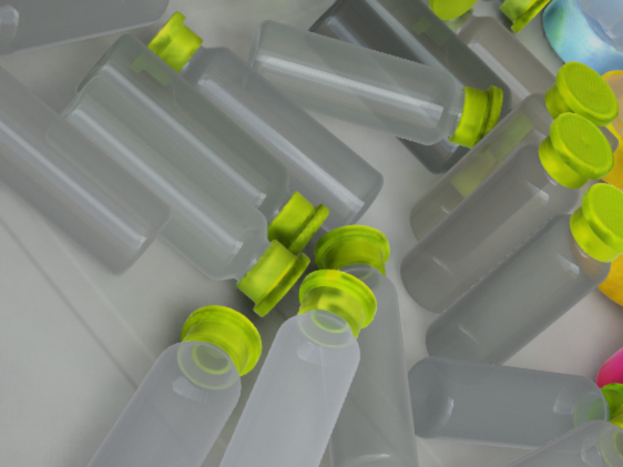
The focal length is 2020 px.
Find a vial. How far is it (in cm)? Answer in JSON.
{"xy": [288, 57], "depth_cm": 48.9}
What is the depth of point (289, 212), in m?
0.462
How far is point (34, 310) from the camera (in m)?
0.419
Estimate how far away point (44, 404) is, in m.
0.406
